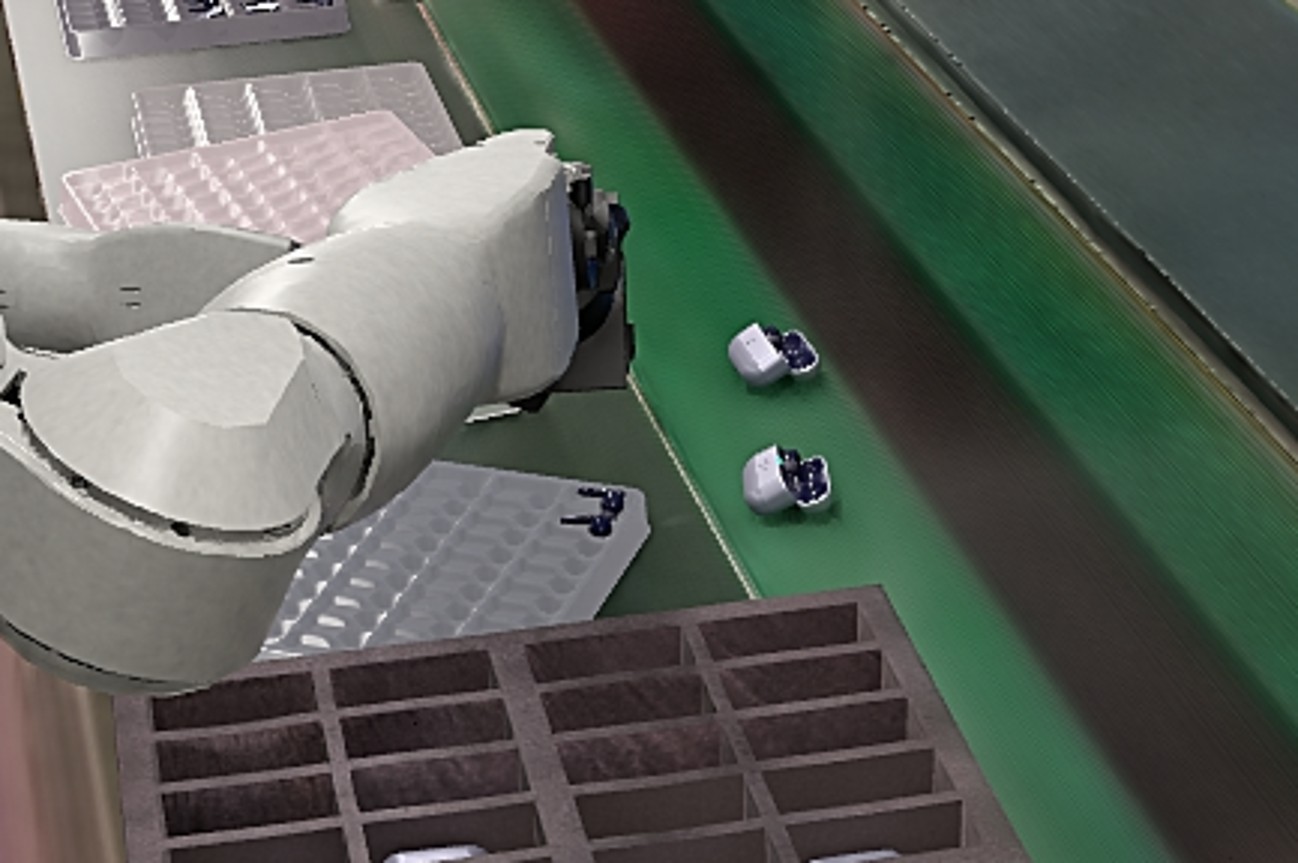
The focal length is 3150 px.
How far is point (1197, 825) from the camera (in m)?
1.724
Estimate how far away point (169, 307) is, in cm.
187.2
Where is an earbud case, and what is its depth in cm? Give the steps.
Position in the image: (807, 483)
Edge pixels: (743, 480), (830, 480)
Size in the image = 830 - 743 = 87 px
Physical size ≈ 5.7 cm
Distance from the camera = focal length · physical size / size in the image = 3150 · 5.7 / 87 = 206.4 cm
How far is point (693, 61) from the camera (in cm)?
280.4
